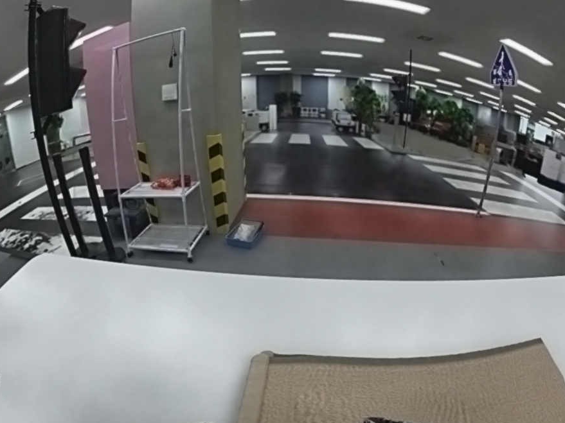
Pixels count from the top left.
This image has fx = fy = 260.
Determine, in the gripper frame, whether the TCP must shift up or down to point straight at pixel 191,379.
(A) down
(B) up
(A) down
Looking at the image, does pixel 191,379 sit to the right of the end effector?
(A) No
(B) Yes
(A) No
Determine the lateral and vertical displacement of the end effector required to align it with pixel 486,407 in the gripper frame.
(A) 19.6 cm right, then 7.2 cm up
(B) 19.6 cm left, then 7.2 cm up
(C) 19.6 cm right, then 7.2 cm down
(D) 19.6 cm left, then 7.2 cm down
(C) 19.6 cm right, then 7.2 cm down
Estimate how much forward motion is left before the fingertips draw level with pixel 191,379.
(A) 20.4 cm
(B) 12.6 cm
(B) 12.6 cm
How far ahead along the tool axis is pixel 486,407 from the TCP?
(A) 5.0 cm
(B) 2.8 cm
(A) 5.0 cm
